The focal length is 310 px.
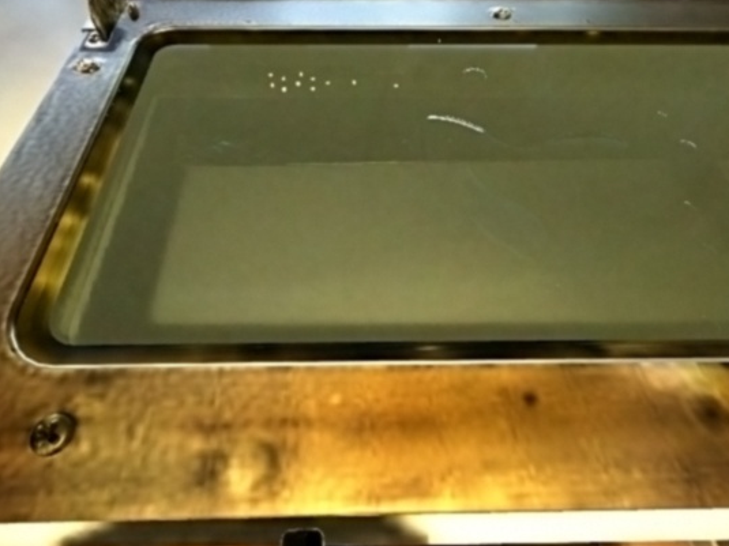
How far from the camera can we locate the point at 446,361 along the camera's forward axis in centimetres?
6.9

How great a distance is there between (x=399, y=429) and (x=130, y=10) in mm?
182

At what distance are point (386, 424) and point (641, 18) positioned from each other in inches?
8.03

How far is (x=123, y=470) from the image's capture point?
0.05 metres

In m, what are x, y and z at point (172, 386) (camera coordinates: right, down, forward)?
(-0.041, 0.024, 0.056)

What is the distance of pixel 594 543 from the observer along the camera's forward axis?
0.90m

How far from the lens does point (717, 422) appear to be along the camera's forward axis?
7.1 centimetres

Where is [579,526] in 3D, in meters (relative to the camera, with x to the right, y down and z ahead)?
(0.075, 0.096, 0.119)

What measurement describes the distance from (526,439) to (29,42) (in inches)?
16.57

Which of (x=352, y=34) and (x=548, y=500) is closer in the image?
(x=548, y=500)

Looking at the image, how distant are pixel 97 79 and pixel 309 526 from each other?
0.18 m

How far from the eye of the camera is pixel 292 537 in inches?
2.75

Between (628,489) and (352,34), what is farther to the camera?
(352,34)

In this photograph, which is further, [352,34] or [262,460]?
[352,34]

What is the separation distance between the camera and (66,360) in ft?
0.18

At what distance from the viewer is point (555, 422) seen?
66mm

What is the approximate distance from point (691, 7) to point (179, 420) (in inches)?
10.18

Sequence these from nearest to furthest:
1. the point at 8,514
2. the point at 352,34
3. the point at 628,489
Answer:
the point at 8,514
the point at 628,489
the point at 352,34

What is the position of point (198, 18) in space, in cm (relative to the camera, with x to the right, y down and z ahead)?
(-7.4, -10.5, 13.0)

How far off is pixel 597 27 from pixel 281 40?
0.13 metres

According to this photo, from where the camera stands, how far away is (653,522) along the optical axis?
124mm

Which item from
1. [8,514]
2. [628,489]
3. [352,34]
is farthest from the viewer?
[352,34]

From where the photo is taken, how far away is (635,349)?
0.08m
